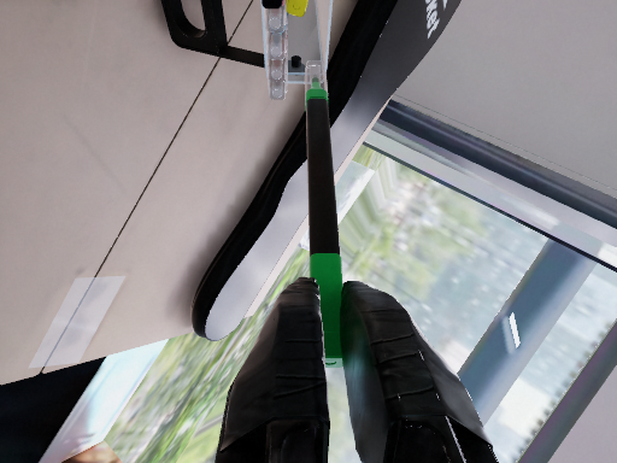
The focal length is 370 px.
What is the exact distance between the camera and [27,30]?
0.609 feet

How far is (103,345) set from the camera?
37.2 centimetres

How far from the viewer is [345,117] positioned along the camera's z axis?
17.49 inches

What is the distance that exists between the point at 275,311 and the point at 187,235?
33.3 cm

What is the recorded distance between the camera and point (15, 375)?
301 millimetres

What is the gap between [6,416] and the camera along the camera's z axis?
95.1 centimetres

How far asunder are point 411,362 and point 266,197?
15.10 inches

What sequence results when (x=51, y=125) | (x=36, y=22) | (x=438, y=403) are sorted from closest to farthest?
1. (x=438, y=403)
2. (x=36, y=22)
3. (x=51, y=125)

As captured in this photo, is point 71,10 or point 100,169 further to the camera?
point 100,169

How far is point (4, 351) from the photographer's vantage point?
0.919ft

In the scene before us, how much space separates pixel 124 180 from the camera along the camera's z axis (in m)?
0.283

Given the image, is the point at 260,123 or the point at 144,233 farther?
the point at 260,123

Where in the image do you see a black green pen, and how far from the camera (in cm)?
[328,262], 11.2 cm

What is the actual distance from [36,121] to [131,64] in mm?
67

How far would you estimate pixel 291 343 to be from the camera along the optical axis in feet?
0.214

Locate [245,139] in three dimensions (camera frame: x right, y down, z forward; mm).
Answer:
(-65, -94, 376)

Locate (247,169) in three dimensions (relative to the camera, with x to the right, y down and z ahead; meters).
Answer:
(-0.068, -0.069, 0.409)

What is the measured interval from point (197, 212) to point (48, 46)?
0.200 metres
